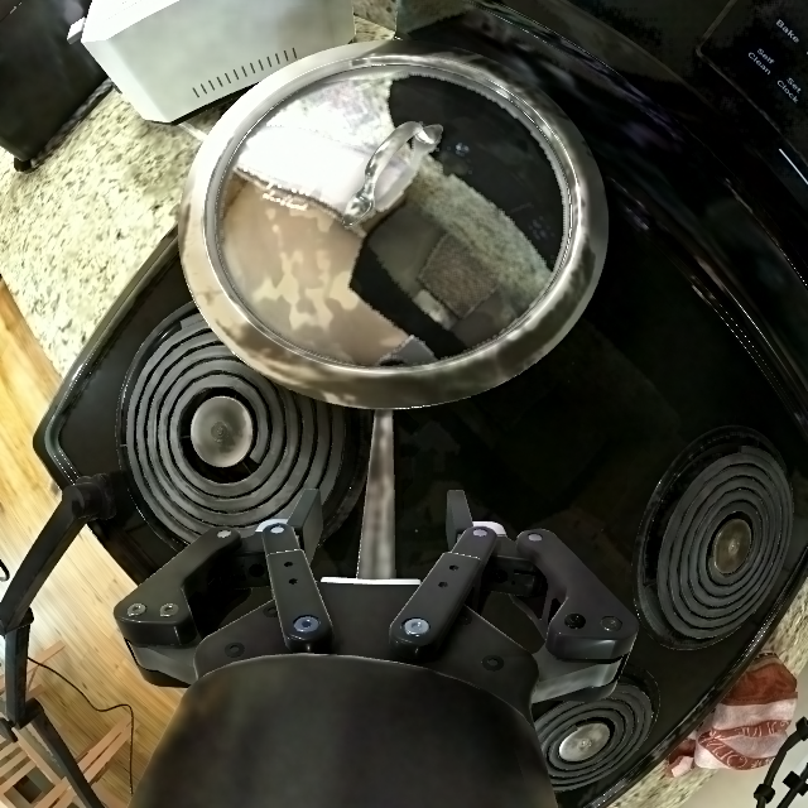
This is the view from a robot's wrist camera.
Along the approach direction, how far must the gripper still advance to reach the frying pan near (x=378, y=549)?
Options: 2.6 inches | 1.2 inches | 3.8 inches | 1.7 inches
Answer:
1.2 inches
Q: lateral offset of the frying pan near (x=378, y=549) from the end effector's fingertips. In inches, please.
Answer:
Left by 0.2 inches
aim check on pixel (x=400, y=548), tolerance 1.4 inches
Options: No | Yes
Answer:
No
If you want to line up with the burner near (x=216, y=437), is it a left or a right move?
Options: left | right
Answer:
left
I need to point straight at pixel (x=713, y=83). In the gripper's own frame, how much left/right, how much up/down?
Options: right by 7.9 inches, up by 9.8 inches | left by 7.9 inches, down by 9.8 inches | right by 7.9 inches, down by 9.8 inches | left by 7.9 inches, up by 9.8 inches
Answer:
right by 7.9 inches, up by 9.8 inches
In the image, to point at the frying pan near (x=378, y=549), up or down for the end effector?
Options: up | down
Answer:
down
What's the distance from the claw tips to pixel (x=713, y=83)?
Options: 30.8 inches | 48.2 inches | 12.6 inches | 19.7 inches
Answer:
12.6 inches
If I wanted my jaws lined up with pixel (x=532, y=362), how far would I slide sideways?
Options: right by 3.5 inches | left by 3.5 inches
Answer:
right by 3.5 inches
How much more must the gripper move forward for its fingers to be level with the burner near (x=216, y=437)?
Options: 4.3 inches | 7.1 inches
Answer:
4.3 inches
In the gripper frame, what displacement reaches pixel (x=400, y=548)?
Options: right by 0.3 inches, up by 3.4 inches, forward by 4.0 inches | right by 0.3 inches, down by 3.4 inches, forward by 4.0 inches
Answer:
right by 0.3 inches, down by 3.4 inches, forward by 4.0 inches
